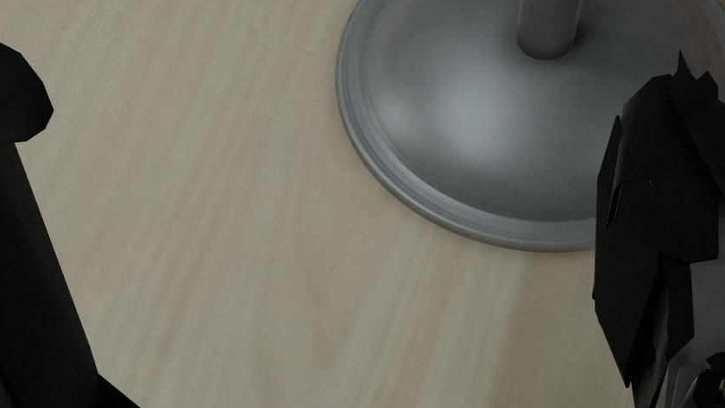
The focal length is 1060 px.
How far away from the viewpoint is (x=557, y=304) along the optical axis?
343 mm

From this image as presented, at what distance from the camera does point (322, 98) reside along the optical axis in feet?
1.27

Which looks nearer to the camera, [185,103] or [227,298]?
[227,298]

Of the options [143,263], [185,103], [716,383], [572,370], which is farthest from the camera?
[185,103]

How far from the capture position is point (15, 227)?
0.339ft

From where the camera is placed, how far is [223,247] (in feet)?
1.18

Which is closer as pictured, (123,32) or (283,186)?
(283,186)

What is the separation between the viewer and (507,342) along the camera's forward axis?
0.34m

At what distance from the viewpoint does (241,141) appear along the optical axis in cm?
38.1

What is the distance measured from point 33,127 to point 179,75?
0.31 metres

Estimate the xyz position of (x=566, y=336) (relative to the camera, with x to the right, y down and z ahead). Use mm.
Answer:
(65, 42, 338)

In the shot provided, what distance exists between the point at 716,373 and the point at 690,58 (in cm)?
31.0

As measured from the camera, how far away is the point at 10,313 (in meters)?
0.10

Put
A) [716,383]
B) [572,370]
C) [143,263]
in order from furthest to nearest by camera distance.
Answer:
[143,263], [572,370], [716,383]

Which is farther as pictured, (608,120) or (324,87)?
(324,87)

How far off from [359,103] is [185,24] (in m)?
0.08

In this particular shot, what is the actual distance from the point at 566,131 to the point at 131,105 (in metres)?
0.16

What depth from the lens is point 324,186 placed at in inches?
14.55

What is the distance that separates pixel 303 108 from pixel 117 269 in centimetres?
8.9

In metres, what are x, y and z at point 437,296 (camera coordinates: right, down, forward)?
(0.024, 0.030, 0.347)

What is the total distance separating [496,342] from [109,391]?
22.0 centimetres

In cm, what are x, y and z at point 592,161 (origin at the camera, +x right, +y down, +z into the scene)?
(7.7, -1.4, 35.6)

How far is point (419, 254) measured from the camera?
0.35 meters
